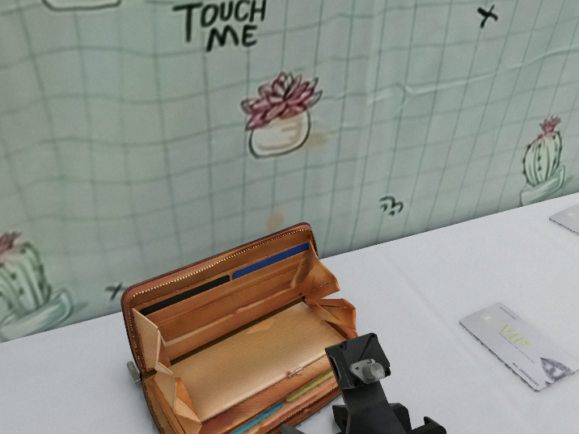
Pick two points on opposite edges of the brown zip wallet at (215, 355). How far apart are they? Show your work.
True size ≈ 19.1 cm
Edge pixels: (143, 391), (334, 299)
Apparent size = sqrt((334 - 143)^2 + (391 - 299)^2) = 212 px
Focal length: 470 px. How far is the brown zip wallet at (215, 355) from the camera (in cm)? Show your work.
Distance = focal length * true size / apparent size = 470 * 19.1 / 212 = 42.3 cm
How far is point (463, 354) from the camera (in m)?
0.434
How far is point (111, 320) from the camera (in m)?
0.501
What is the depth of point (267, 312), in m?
0.470
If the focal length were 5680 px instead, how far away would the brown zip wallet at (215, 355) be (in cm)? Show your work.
Distance = focal length * true size / apparent size = 5680 * 19.1 / 212 = 511.7 cm
